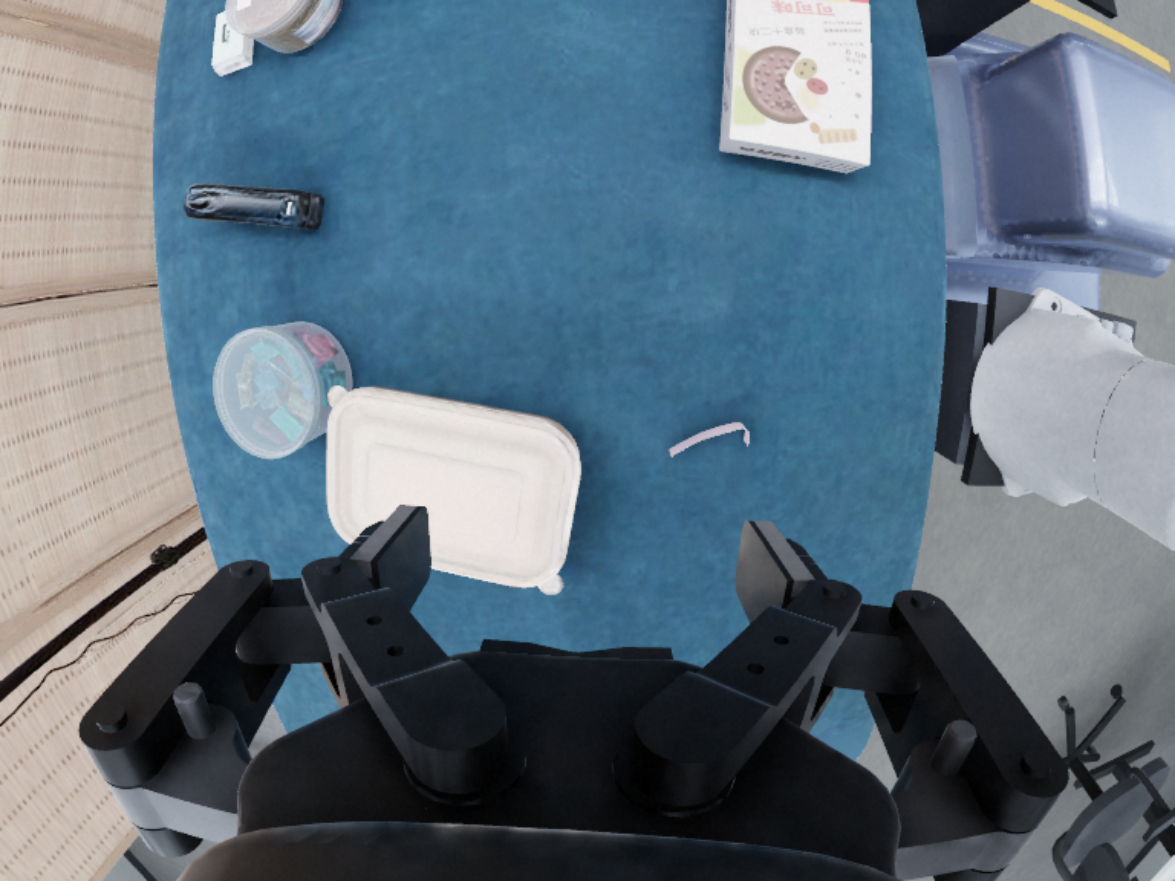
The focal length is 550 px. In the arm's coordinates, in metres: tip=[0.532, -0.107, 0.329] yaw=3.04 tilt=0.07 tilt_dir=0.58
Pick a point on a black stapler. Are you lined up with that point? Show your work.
Black stapler: pixel (297, 205)
Going straight down, the gripper lands at: (613, 376)
Offset right in the image ≈ -0.242 m
Offset up in the image ≈ 0.133 m
Image right, in the arm's axes = (cos(yaw), sin(yaw)) = (cos(3.04), sin(3.04)) = (-0.995, 0.101)
Image up, in the arm's axes = (-sin(yaw), cos(yaw)) = (-0.101, -0.995)
Move = offset right * image right + offset up * image up = -0.242 * (-0.995, 0.101) + 0.133 * (-0.101, -0.995) = (0.227, -0.157) m
Goal = tip + move = (0.532, -0.107) + (0.227, -0.157) = (0.759, -0.264) m
Length of the move = sqrt(0.227^2 + (-0.157)^2) = 0.276 m
Lined up (within 0.02 m)? 0.276 >= 0.02, so no
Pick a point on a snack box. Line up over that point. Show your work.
Snack box: pixel (817, 97)
Going straight down, the gripper lands at: (613, 376)
Offset right in the image ≈ 0.131 m
Offset up in the image ≈ 0.211 m
Image right, in the arm's axes = (cos(yaw), sin(yaw)) = (cos(3.04), sin(3.04)) = (-0.995, 0.101)
Image up, in the arm's axes = (-sin(yaw), cos(yaw)) = (-0.101, -0.995)
Move = offset right * image right + offset up * image up = 0.131 * (-0.995, 0.101) + 0.211 * (-0.101, -0.995) = (-0.152, -0.197) m
Goal = tip + move = (0.532, -0.107) + (-0.152, -0.197) = (0.380, -0.304) m
Length of the move = sqrt((-0.152)^2 + (-0.197)^2) = 0.249 m
Lined up before moving (within 0.02 m)? 0.249 >= 0.02, so no
